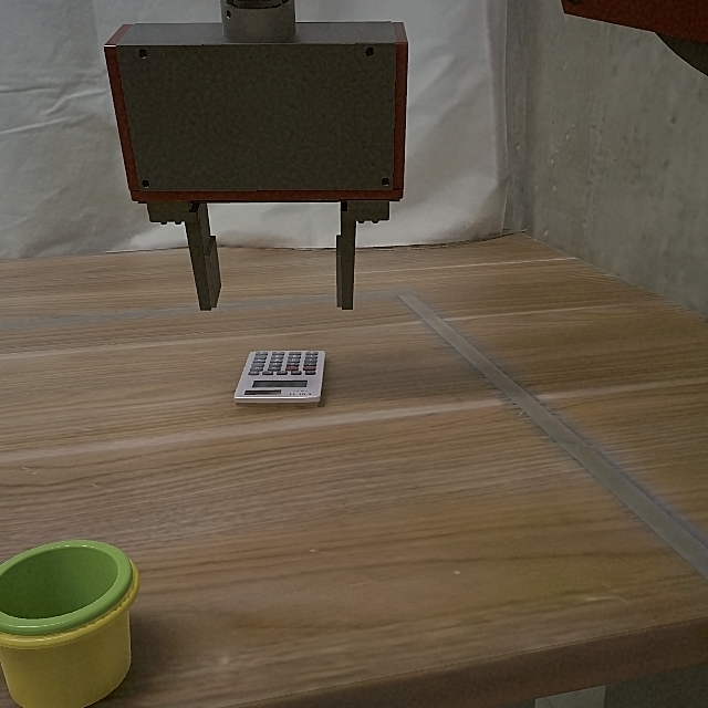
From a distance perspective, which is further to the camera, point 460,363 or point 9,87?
point 9,87

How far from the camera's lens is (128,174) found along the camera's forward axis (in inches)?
17.13

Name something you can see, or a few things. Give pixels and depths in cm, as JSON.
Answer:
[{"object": "small green yellow cup", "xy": [45, 574], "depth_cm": 30.1}, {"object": "small yellow green container", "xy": [90, 668], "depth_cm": 27.4}, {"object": "white pocket calculator", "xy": [300, 379], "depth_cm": 54.2}]

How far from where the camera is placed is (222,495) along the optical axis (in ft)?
1.359

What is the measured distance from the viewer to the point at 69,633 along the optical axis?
26.1cm

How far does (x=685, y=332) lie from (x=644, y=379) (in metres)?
0.119

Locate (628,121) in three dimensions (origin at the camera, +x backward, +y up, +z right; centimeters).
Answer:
(-78.4, 22.5, 26.5)

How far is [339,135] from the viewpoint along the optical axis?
0.424 m

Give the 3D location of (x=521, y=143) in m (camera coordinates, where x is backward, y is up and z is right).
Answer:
(-1.019, 0.264, 0.210)

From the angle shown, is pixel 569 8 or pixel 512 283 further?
pixel 512 283

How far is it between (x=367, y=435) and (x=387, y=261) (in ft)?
1.408

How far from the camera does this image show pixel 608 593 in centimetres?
33.5

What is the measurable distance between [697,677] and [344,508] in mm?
523

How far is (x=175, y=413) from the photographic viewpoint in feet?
1.674

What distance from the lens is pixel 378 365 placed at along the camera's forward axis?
58.4 centimetres

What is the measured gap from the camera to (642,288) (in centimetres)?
76.8

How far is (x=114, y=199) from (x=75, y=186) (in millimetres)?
45

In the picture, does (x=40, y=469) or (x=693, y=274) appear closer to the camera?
(x=40, y=469)
